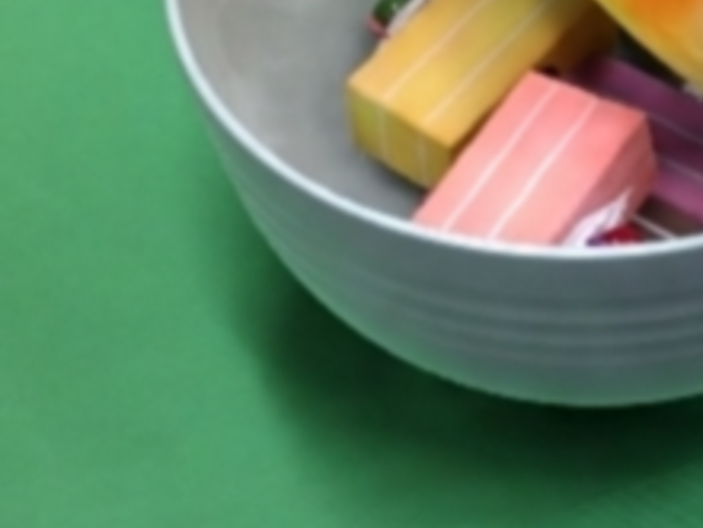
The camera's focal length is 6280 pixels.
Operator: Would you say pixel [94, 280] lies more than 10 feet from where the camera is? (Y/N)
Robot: N
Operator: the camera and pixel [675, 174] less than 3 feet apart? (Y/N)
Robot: N
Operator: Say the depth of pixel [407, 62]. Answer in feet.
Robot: 4.9 feet
